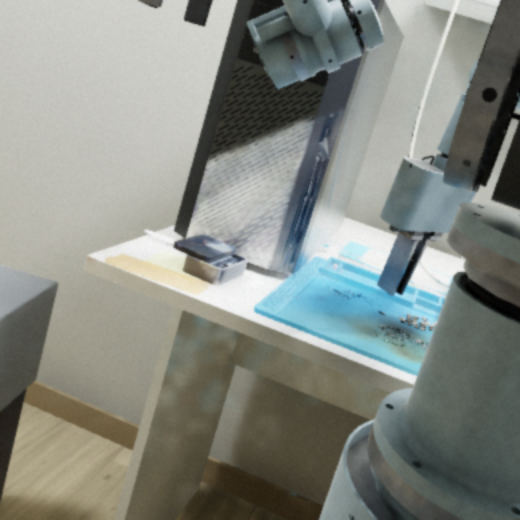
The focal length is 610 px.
> Report the depth value at the blue silicone mat seen at column 346, row 327.
A) 100.5 inches
B) 55.6 inches
C) 30.8 inches
C
> Any idea how wide the black case is?
A) 2.4 inches
B) 4.1 inches
B
> depth of the black case
A) 45.7 inches
B) 30.9 inches
B
